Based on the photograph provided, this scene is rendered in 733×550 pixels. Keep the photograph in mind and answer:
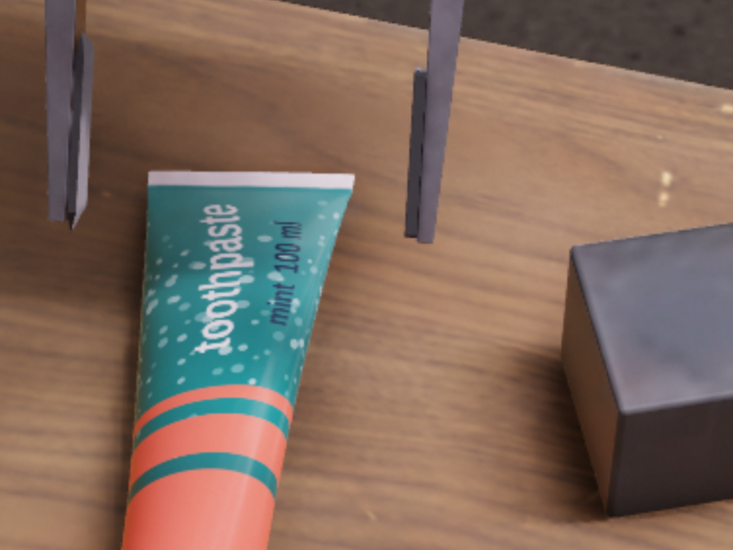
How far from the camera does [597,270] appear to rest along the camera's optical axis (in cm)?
90.6

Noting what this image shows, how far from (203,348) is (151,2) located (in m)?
0.154

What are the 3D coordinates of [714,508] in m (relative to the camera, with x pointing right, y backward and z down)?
(0.092, -0.917, 0.061)

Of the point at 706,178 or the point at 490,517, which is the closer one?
the point at 490,517

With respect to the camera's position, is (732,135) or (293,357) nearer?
(293,357)

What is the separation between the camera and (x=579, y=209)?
0.981 m

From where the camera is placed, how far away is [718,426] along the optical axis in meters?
0.890

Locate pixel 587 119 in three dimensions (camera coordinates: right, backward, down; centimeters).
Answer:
(6.4, -100.2, -4.5)

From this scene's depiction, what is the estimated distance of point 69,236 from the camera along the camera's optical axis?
3.191 ft

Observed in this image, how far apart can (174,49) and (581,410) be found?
177 millimetres

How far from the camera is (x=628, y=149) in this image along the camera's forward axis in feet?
3.267

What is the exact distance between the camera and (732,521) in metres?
0.915

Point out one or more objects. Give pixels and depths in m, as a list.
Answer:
- gray block (677, 336): 0.893 m

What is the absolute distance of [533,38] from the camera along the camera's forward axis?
220.3cm

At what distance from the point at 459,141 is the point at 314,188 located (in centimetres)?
4.7

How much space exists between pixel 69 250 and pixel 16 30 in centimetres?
8.5

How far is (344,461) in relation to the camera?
0.926 metres
